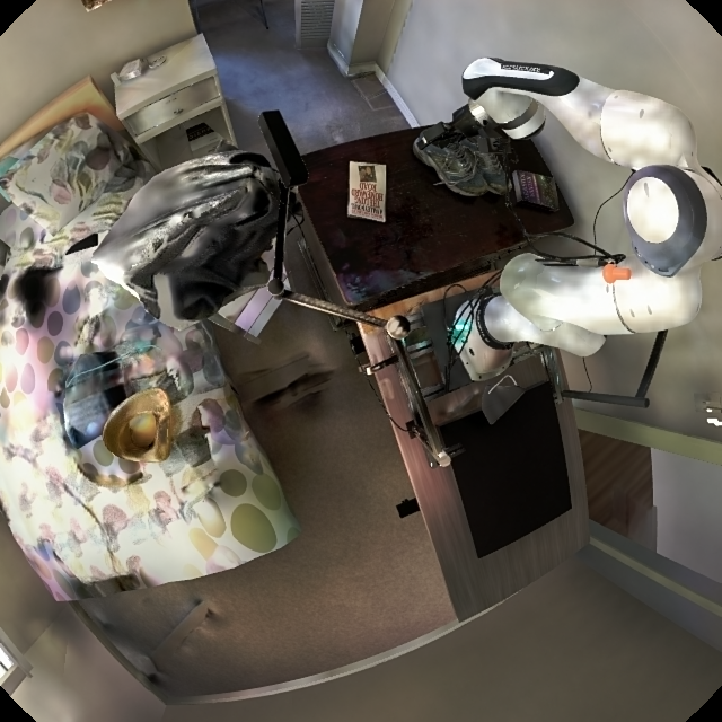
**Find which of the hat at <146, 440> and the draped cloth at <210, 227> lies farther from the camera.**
the hat

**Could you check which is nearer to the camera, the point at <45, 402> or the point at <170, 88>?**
the point at <170, 88>

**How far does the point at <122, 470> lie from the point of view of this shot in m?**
1.111 metres

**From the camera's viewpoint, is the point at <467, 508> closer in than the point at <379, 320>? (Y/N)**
N

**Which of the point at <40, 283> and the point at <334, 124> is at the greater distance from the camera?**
the point at <334, 124>

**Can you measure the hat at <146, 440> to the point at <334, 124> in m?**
1.915 metres

